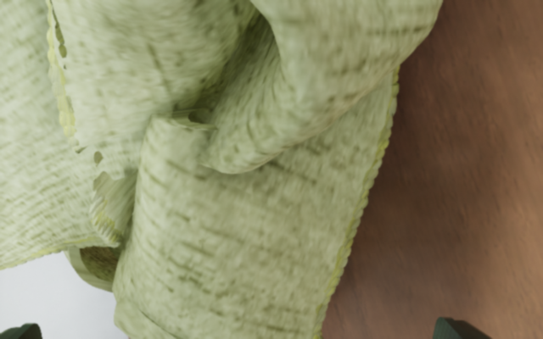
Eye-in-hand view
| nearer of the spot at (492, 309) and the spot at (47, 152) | spot at (47, 152) |
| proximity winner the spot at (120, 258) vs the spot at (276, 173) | spot at (276, 173) |
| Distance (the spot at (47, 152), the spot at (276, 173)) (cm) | 5.3 |
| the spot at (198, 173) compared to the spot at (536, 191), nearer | spot at (198, 173) |
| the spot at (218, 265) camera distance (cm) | 11.6 |
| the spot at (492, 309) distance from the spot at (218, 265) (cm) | 8.4 |
